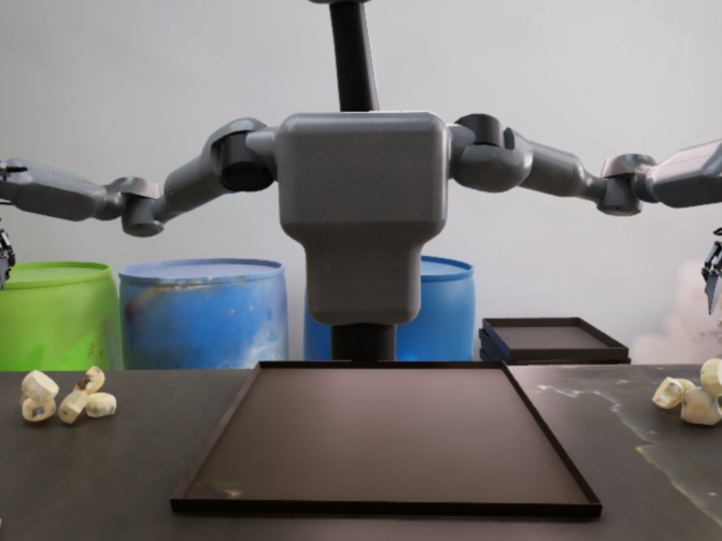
what is distance of point 190,207 to the camera
I need it in cm. 131 cm
Tell me if point 344,232 is nearer to the camera than 60 cm. (yes/no) no
Check which of the pale rounded chunk seen at 715,378 and point 28,184 is farther from the camera. point 28,184
Kindly provide the distance between point 395,188 and the pale rounded chunk seen at 715,378. I need it in cm. 58 cm
How far are point 157,354 and point 28,184 from each other? I need it in cm. 98 cm
depth of point 350,268
I need it in cm. 118 cm
What distance separates point 157,354 from the camera? I need it in cm. 205 cm
How far does the camera sit from point 395,188? I need it in cm. 114 cm
